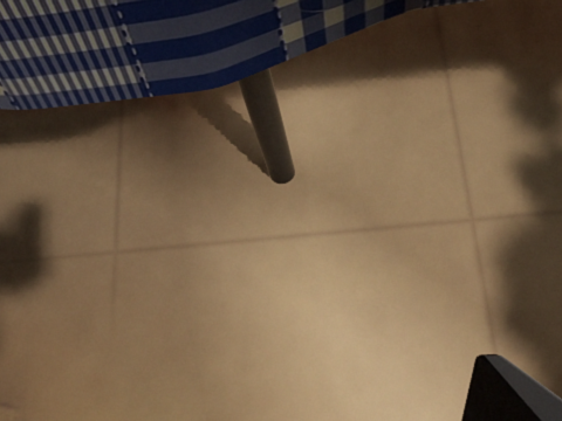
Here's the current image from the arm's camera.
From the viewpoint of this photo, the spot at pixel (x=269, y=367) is 33.8 inches away.
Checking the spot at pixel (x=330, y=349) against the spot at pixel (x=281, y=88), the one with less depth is the spot at pixel (x=330, y=349).
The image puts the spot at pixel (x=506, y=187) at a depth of 35.7 inches.
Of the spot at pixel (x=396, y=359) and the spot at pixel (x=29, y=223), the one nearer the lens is the spot at pixel (x=396, y=359).
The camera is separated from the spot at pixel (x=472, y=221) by 35.3 inches.
